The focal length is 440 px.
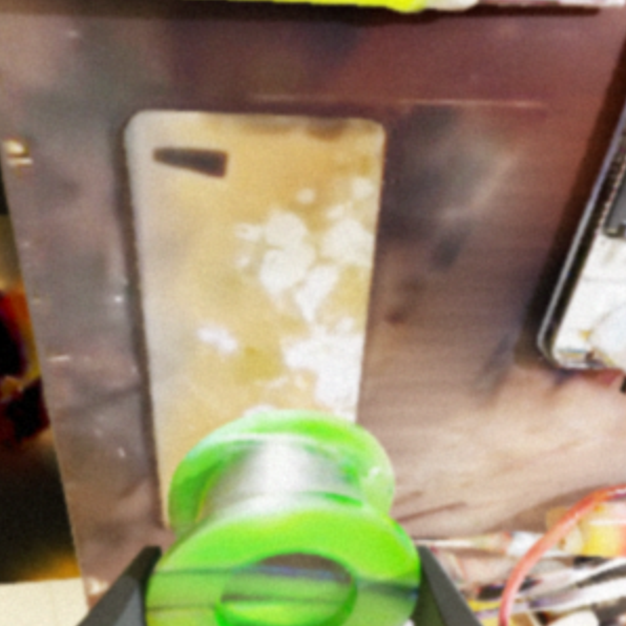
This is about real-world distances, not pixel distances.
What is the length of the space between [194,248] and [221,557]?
75 millimetres

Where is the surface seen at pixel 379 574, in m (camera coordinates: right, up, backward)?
(0.012, -0.043, -0.095)

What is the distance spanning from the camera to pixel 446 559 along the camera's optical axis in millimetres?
239

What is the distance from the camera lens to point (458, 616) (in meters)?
0.084

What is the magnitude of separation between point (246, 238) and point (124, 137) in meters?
0.044

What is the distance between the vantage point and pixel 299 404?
0.171 metres

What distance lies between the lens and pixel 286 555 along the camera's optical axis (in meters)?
0.093

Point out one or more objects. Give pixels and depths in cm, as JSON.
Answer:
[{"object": "green solder wire spool", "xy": [301, 543], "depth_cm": 8.9}]

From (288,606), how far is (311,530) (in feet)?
0.073

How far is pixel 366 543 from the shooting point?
0.091 meters

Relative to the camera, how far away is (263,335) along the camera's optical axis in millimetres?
151

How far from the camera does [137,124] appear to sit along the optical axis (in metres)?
0.104

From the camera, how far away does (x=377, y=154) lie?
11.8cm

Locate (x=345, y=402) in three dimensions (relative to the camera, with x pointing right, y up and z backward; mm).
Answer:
(12, -26, -174)
